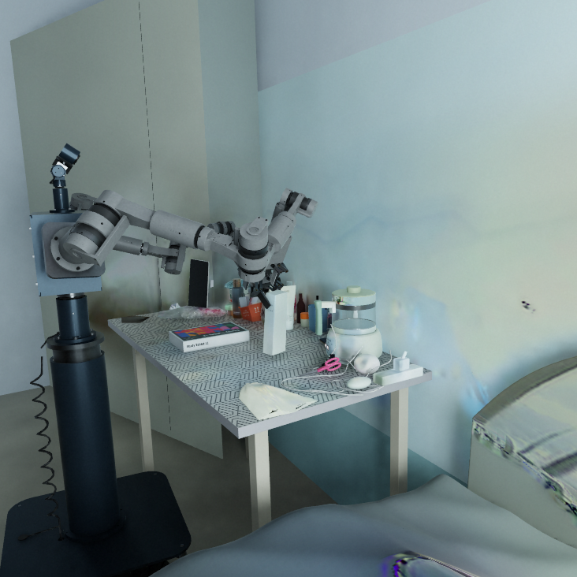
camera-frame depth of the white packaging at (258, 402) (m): 1.42
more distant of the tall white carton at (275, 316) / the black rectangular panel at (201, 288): black rectangular panel
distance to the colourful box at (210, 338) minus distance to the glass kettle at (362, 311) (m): 0.26
